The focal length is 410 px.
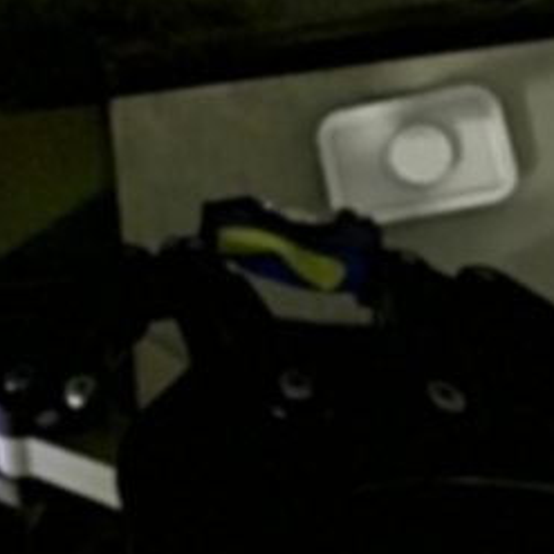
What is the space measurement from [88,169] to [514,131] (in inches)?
28.74

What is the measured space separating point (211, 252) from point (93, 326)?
0.131ft

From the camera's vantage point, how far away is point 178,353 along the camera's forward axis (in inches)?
16.60

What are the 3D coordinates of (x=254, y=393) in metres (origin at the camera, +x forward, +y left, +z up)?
(0.079, 0.006, -0.018)

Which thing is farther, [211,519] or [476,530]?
[211,519]

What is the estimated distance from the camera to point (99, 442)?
75 mm

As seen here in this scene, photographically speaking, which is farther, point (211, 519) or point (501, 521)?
point (211, 519)

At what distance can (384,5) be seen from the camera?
17.29 inches

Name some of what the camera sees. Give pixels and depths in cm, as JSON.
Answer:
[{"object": "white container", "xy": [422, 155], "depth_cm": 36.6}, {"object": "blue yellow wrapper", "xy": [272, 241], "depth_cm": 14.0}]

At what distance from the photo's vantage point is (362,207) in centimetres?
38.3

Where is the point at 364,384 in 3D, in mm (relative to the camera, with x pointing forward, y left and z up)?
(91, -14, -18)

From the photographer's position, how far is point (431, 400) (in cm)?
8.2

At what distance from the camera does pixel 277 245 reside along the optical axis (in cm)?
14.0

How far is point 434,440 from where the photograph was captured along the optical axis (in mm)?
81

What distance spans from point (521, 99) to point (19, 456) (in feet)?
1.59

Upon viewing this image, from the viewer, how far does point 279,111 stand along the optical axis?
0.39m

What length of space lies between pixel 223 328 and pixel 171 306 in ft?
0.12
